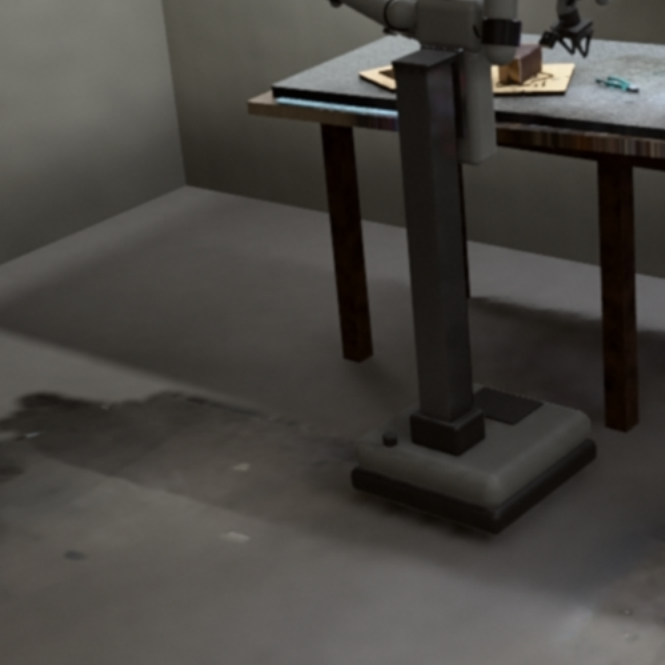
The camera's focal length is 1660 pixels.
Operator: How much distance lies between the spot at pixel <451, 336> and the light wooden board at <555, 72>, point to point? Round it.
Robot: 0.9 m
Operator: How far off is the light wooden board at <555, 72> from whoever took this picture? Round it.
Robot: 4.6 m
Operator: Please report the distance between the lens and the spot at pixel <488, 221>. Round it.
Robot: 6.1 m
